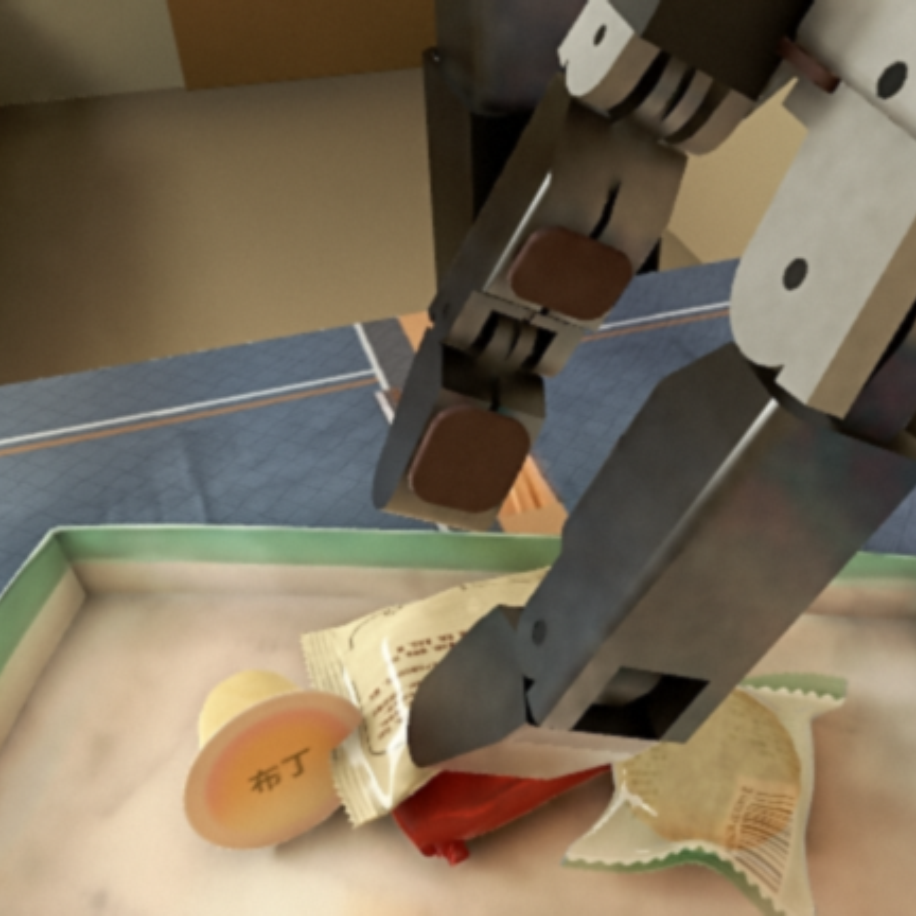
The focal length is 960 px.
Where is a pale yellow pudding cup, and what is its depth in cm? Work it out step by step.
Location: (259, 802)
Endpoints: (246, 849), (291, 680)
Size in pixels = sqrt((291 - 246)**2 + (849 - 680)**2) = 175 px
True size ~ 4.5 cm
Depth = focal length * true size / size in pixels = 960 * 4.5 / 175 = 24.7 cm
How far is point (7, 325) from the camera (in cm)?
182.7
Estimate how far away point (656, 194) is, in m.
0.24
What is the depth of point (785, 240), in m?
0.14
